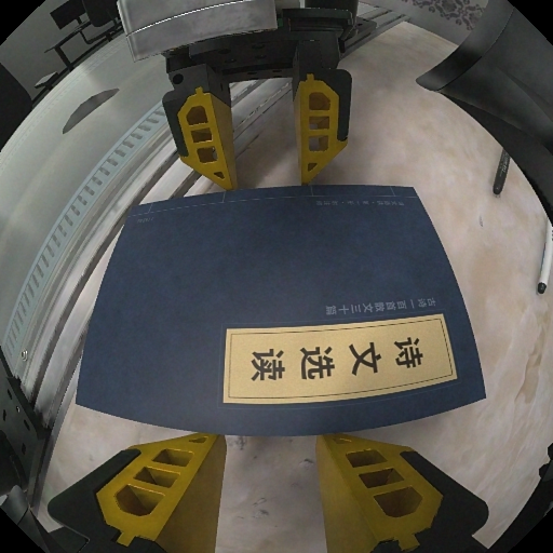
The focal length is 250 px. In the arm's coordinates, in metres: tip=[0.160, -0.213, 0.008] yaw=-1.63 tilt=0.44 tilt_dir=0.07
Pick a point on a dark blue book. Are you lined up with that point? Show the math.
Dark blue book: at (203, 297)
Spot straight below the gripper: (276, 416)
Gap right in the image: about -0.029 m
Gap up in the image: about 0.059 m
Image right, in the arm's axes = (cos(yaw), sin(yaw)) = (cos(-1.63), sin(-1.63)) = (-0.059, -0.998)
Image up, in the arm's axes = (-sin(yaw), cos(yaw)) = (0.998, -0.059)
Move = gap right * image right + gap up * image up = -0.029 * (-0.059, -0.998) + 0.059 * (0.998, -0.059) = (0.061, 0.025) m
Goal = tip + move = (0.160, -0.213) + (0.061, 0.025) = (0.221, -0.188) m
Distance to move = sqrt(0.061^2 + 0.025^2) = 0.066 m
Lined up (within 0.02 m)? 0.066 >= 0.02, so no
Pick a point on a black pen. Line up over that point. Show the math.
Black pen: at (506, 160)
Spot straight below the gripper: (276, 416)
Gap right in the image: about 0.209 m
Gap up in the image: about 0.178 m
Image right, in the arm's axes = (cos(yaw), sin(yaw)) = (cos(-1.63), sin(-1.63)) = (-0.059, -0.998)
Image up, in the arm's axes = (-sin(yaw), cos(yaw)) = (0.998, -0.059)
Move = gap right * image right + gap up * image up = 0.209 * (-0.059, -0.998) + 0.178 * (0.998, -0.059) = (0.165, -0.219) m
Goal = tip + move = (0.160, -0.213) + (0.165, -0.219) = (0.325, -0.432) m
Distance to move = sqrt(0.165^2 + (-0.219)^2) = 0.274 m
Lined up before the move (within 0.02 m)? 0.274 >= 0.02, so no
